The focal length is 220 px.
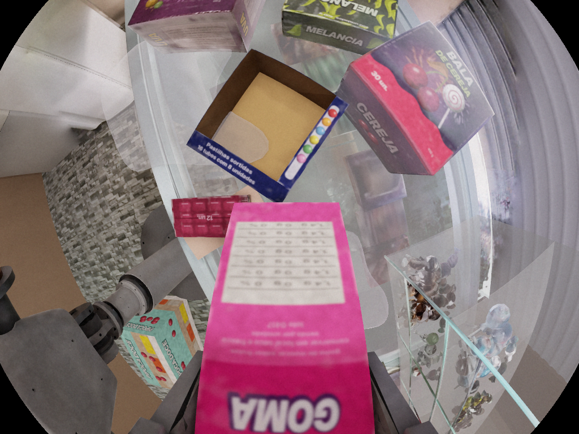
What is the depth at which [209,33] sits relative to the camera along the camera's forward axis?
0.603ft

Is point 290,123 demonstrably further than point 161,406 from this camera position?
Yes

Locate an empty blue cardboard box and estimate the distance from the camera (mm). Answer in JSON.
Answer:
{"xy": [257, 79], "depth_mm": 244}

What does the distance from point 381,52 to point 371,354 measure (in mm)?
211

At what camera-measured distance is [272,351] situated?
0.062 m

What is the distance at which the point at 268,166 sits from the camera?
0.266 m

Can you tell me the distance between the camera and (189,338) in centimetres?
137.3

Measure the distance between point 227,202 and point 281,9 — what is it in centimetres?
23.6

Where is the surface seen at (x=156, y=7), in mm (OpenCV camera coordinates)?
(-149, -235, 137)

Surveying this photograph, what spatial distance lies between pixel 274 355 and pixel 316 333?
16 millimetres

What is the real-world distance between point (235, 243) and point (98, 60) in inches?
58.66

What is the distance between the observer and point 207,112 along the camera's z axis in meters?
0.200

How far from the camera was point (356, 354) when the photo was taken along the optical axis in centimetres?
6.1

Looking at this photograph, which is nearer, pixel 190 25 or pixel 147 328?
pixel 190 25

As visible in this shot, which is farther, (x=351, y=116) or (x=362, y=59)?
(x=351, y=116)

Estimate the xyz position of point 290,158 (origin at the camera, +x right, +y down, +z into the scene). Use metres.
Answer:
(0.001, -0.071, 0.264)

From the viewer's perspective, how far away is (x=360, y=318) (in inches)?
2.75

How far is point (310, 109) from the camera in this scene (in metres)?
0.251
